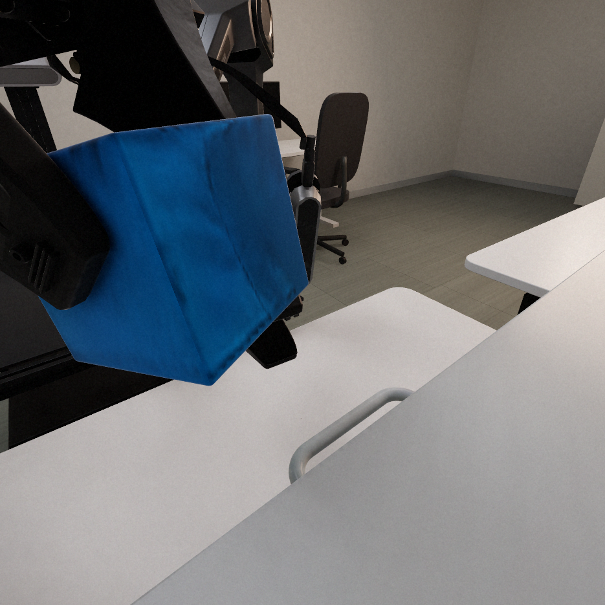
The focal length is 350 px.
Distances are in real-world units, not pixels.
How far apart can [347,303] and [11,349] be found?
1736 millimetres

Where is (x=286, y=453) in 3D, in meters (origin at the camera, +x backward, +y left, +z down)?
(-0.457, 0.020, 0.193)

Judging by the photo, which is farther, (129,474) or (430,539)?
(129,474)

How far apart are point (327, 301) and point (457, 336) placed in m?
1.518

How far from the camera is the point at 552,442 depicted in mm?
78

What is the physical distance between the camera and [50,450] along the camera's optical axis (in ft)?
1.534

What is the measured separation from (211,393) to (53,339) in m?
0.310

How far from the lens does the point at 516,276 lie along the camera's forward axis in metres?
0.863

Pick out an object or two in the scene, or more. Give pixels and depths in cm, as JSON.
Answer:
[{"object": "blue block", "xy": [187, 318], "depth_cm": 6.5}]

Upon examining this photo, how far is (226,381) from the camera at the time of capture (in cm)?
57.2

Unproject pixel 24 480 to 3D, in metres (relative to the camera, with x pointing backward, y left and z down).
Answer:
(-0.433, 0.335, 0.215)

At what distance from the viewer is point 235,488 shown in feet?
1.375

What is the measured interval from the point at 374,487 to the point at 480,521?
0.019 m

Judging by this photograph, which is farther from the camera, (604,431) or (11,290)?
(11,290)

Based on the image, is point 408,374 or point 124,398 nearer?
point 408,374

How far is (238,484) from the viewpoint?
1.390 ft

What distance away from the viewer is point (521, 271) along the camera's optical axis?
887mm

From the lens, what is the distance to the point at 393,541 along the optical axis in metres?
0.062
